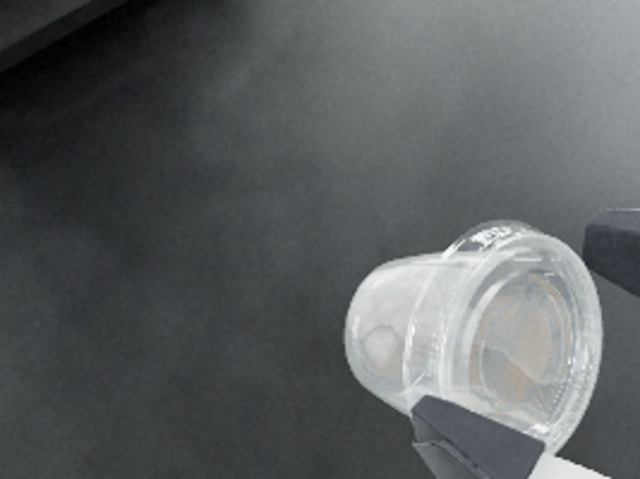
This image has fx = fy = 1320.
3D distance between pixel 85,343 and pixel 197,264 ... 5.2 cm
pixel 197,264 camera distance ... 49.3 cm
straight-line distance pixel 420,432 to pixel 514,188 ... 29.5 cm
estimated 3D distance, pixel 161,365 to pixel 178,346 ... 1.0 cm
